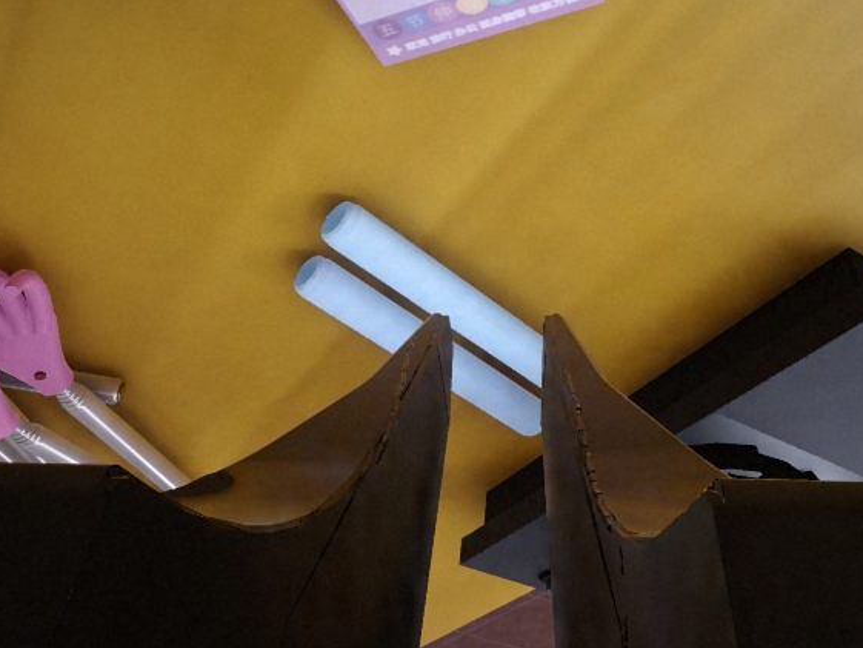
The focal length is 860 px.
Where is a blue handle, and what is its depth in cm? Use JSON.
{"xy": [363, 308], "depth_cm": 25.0}
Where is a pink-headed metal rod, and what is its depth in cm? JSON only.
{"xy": [34, 331], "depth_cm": 26.0}
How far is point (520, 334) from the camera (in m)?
0.259
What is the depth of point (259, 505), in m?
0.068
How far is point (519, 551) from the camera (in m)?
0.324
